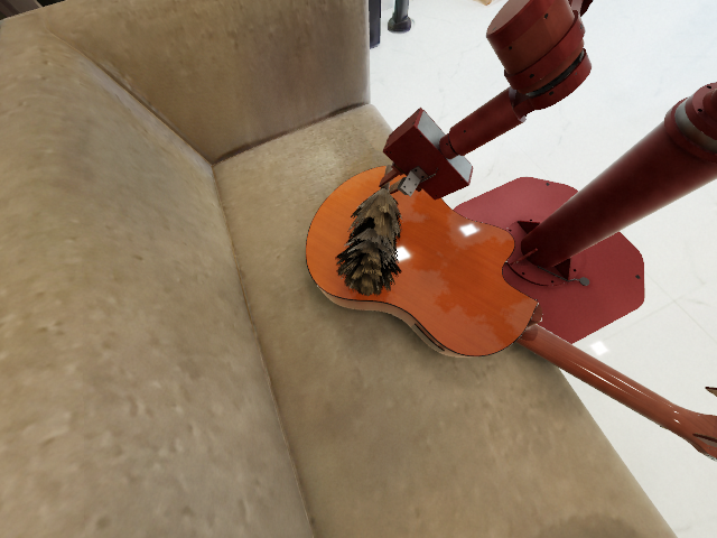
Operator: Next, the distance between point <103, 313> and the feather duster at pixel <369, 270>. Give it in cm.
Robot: 34.9 cm.
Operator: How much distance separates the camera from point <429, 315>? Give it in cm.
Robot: 46.7 cm.
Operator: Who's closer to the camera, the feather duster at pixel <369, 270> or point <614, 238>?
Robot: The feather duster at pixel <369, 270>.
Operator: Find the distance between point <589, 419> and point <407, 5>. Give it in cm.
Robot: 237.1 cm.
